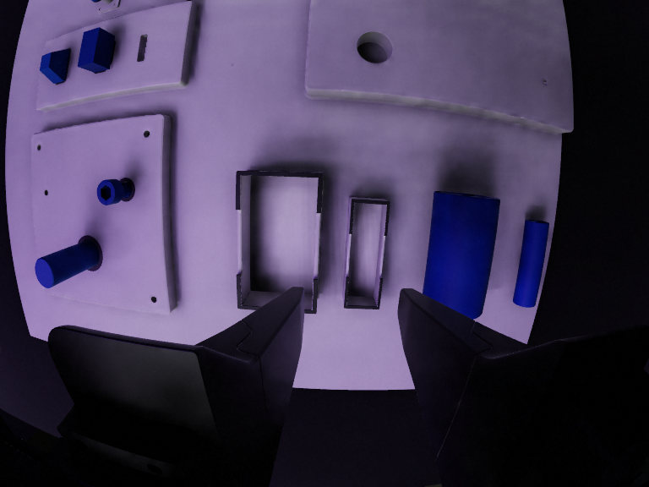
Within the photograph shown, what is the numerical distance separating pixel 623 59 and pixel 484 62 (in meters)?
0.154

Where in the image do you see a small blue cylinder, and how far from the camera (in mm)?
(113, 195), 131 mm

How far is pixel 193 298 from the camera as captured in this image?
171 millimetres

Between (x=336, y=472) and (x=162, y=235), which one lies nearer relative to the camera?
(x=162, y=235)

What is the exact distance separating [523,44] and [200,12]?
0.176m

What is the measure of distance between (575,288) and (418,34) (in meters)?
0.194

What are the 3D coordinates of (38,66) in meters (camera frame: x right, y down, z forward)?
(-0.201, -0.124, 0.137)

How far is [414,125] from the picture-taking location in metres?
0.151

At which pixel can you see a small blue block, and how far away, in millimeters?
(48, 66), 116 millimeters

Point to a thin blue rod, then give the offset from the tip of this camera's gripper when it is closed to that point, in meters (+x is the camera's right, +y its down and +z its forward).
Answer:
(530,265), offset (0.105, -0.008, 0.044)

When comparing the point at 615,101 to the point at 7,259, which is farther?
the point at 7,259

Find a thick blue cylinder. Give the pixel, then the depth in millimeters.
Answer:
(471,223), 129 millimeters

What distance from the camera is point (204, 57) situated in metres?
0.142

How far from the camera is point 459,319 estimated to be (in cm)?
7.6

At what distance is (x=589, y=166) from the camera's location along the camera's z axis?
6.26 inches

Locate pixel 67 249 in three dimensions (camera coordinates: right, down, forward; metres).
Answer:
(-0.138, 0.003, 0.134)

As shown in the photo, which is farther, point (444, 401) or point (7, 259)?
point (7, 259)

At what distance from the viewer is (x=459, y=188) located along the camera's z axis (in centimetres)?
15.8

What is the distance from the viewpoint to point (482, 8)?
12.2 cm

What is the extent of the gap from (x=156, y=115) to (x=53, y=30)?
13.3cm

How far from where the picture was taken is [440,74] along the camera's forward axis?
0.132 meters

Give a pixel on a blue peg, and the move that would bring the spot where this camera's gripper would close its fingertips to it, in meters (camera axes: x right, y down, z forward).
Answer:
(51,274), offset (-0.144, -0.005, 0.008)
